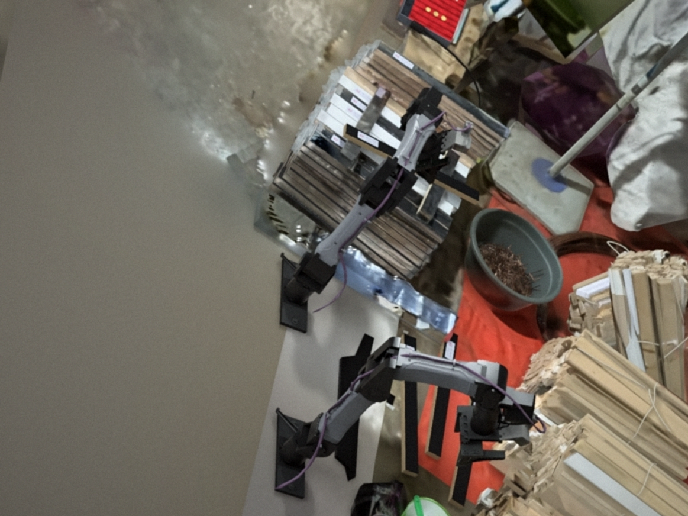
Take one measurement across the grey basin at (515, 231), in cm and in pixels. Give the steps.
Real size ≈ 30.4 cm
Opposite edges: (498, 208), (523, 307)
Size in pixels = √((523 - 498)² + (307 - 208)²) = 102 px
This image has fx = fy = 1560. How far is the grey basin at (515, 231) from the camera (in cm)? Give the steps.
Distance = focal length · real size / size in pixels = 1560 · 30.4 / 102 = 464.9 cm
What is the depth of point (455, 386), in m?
3.348
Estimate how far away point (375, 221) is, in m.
4.100
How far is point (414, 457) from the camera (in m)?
3.860
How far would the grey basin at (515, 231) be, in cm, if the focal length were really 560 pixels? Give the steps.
Distance = focal length · real size / size in pixels = 560 · 30.4 / 102 = 166.9 cm
